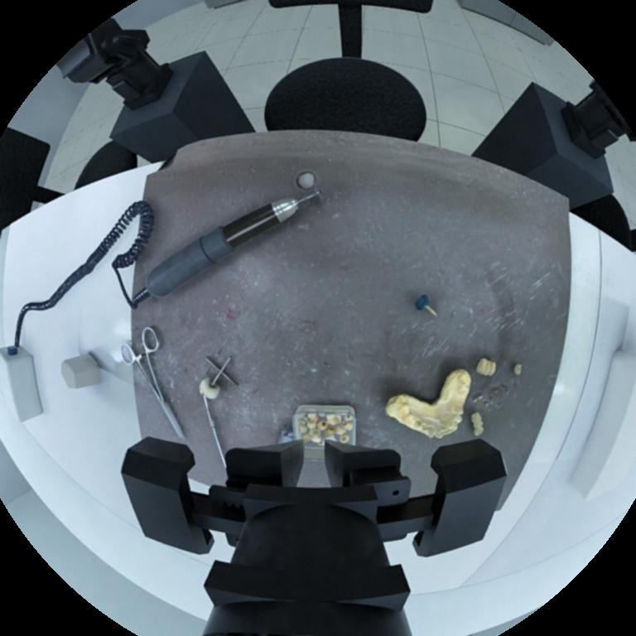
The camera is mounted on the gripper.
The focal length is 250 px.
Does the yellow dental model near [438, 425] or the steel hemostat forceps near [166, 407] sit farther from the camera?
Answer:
It's the steel hemostat forceps.
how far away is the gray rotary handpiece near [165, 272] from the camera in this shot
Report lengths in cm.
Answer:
About 18.4 centimetres.
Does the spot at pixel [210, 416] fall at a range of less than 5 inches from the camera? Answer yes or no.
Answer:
no
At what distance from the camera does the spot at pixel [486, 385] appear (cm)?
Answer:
Looks like 18.8 centimetres.
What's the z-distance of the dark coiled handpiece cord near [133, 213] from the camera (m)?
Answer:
Somewhere near 0.205 metres.
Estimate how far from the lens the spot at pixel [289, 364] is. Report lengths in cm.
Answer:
Its depth is about 20.6 centimetres.
